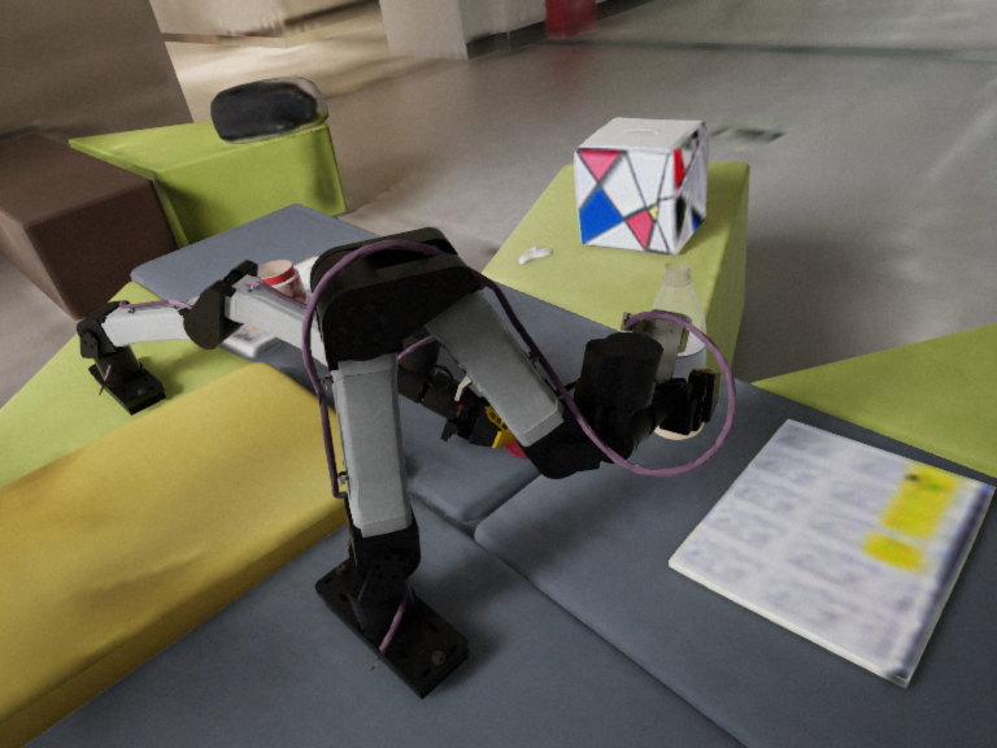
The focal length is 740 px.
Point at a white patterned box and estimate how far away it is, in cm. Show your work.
Position in the image: (635, 204)
Edge pixels: (575, 183), (707, 189)
Span in pixels = √((707 − 575)² + (189 − 183)²) = 132 px
Physical span ≈ 27.1 cm
Depth = focal length × physical span / span in pixels = 740 × 27.1 / 132 = 151.9 cm
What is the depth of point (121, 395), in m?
1.26
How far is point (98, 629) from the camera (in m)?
0.82
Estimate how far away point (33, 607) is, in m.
0.86
